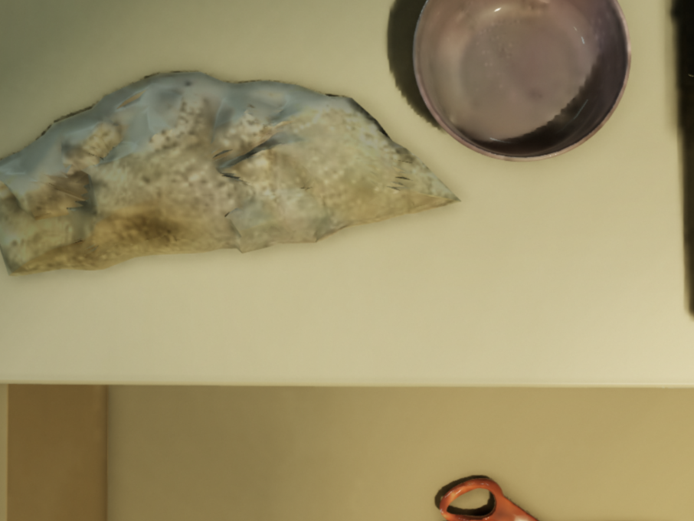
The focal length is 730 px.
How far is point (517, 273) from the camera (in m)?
0.435
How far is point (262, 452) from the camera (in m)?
0.650
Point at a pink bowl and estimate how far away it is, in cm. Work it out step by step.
Position in the image: (547, 54)
Edges: (412, 55), (631, 55)
Size in pixels = 631 - 412 = 219 px
True size: about 11.8 cm
Depth = focal length * true size / size in pixels = 730 * 11.8 / 219 = 39.3 cm
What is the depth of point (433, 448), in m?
0.650
